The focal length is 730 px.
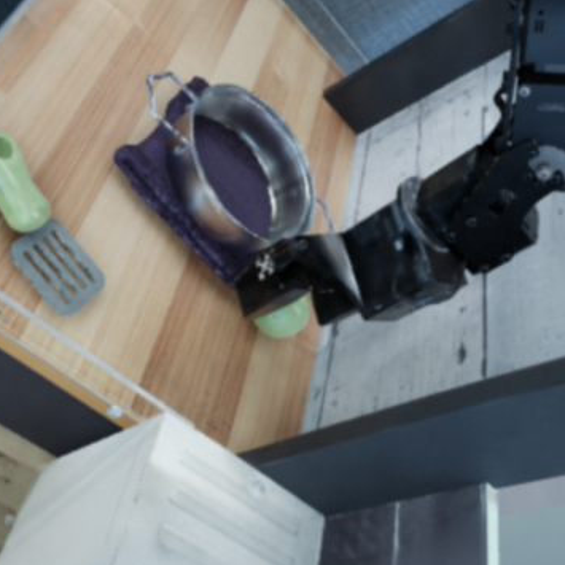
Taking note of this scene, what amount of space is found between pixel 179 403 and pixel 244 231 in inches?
3.71

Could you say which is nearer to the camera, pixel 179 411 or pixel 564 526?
pixel 179 411

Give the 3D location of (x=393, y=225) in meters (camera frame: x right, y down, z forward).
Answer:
(0.052, -0.027, 0.338)

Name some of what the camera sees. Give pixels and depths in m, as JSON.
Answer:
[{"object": "purple towel", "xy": [153, 193], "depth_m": 0.380}, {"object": "metal pan", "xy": [252, 116], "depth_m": 0.439}]

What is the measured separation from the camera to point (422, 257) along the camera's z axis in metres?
0.33

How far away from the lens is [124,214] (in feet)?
1.22

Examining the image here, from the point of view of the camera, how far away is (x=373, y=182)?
0.54 metres

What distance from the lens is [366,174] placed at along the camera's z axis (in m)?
0.55

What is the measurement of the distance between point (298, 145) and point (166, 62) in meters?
0.09

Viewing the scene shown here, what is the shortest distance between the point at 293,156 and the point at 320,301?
0.303ft

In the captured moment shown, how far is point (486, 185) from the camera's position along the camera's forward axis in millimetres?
299

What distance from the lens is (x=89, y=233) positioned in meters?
0.35

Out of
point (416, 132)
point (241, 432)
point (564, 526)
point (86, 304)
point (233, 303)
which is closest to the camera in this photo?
point (86, 304)

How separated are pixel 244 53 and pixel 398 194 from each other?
9.14 inches

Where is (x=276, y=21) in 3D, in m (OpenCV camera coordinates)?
(-0.005, -0.205, 0.564)

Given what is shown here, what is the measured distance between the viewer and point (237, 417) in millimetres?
383

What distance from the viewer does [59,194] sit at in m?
0.34

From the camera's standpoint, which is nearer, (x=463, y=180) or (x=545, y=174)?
(x=545, y=174)
